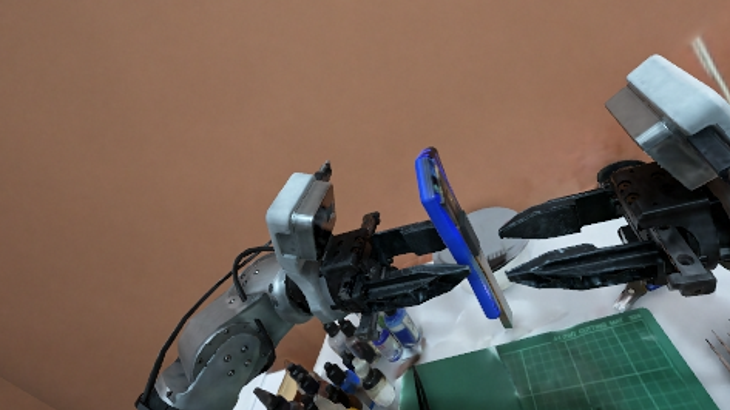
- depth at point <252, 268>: 11 in.
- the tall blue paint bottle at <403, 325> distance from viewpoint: 17 in.
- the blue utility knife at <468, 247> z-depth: 7 in.
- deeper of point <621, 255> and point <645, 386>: Point <645, 386>.
